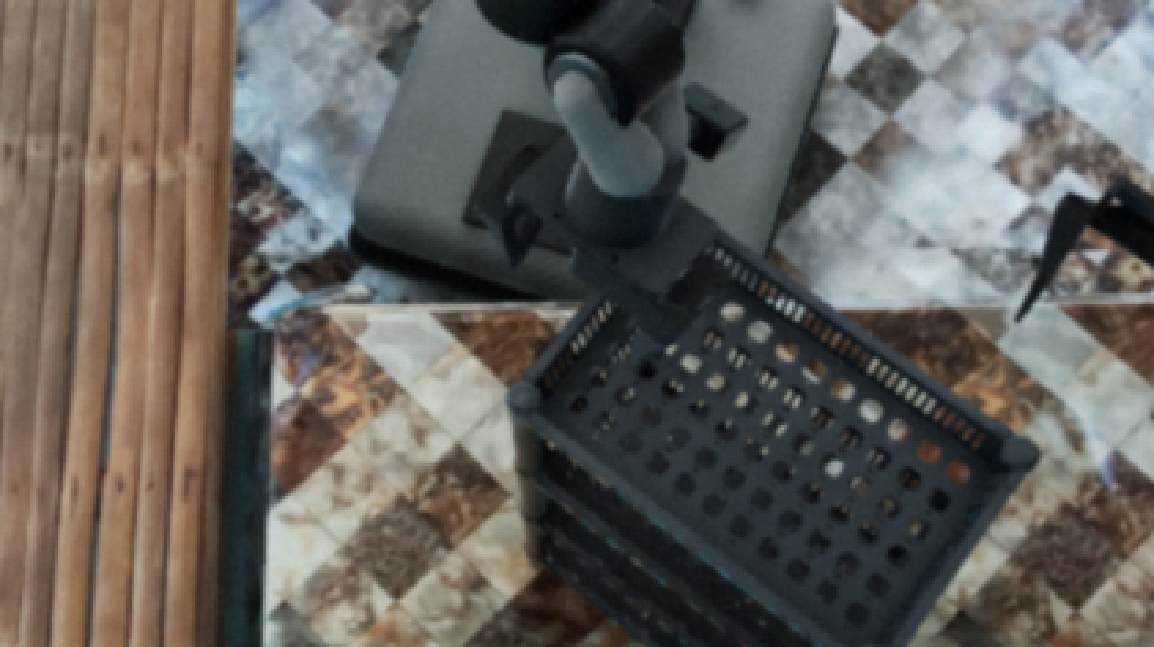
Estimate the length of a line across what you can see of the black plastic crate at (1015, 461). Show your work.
Real size ≈ 25.6 cm
Opposite edges: (578, 308), (956, 573)
Size in pixels = √((956 − 578)² + (573 − 308)²) = 462 px
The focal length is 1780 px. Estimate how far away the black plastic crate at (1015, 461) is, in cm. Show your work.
Distance from the camera = focal length × real size / size in pixels = 1780 × 25.6 / 462 = 98.6 cm
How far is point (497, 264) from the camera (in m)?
2.038
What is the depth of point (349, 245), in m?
2.151
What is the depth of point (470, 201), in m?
2.046
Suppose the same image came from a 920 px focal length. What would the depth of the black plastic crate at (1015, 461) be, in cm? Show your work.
Distance from the camera = focal length × real size / size in pixels = 920 × 25.6 / 462 = 51.0 cm
